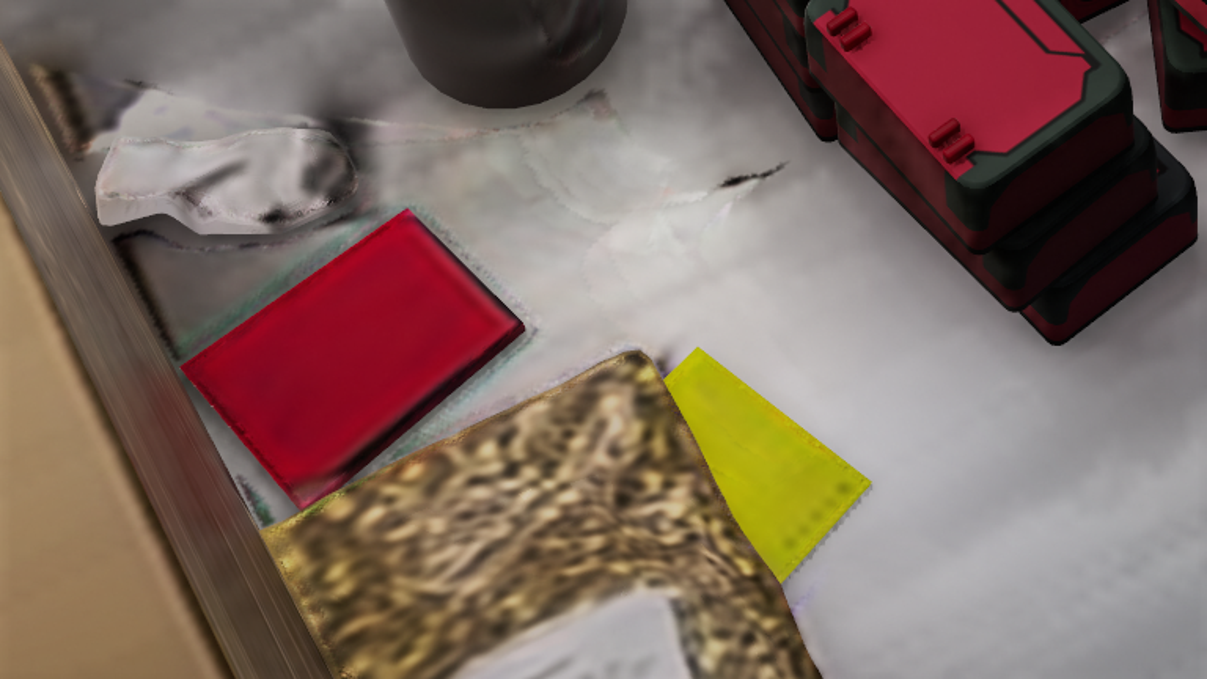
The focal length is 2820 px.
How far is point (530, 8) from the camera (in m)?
1.08
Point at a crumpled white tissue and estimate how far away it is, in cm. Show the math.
Pixel: (222, 173)
Edges: (97, 180), (357, 180)
Span in the image = 357 - 97 = 260 px
Real span: about 10.5 cm
Distance = focal length * real span / span in the image = 2820 * 10.5 / 260 = 113.9 cm
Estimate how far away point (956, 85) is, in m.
0.97
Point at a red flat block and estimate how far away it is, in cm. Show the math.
Pixel: (404, 289)
Edges: (242, 442), (458, 259)
Span in the image = sqrt((458 - 242)^2 + (442 - 259)^2) = 283 px
Real span: about 11.2 cm
Distance = focal length * real span / span in the image = 2820 * 11.2 / 283 = 111.6 cm
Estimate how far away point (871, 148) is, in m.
1.04
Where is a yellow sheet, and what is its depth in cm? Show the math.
Pixel: (792, 511)
Edges: (667, 389), (826, 532)
Span in the image = sqrt((826 - 667)^2 + (532 - 389)^2) = 214 px
Real span: about 8.5 cm
Distance = focal length * real span / span in the image = 2820 * 8.5 / 214 = 112.0 cm
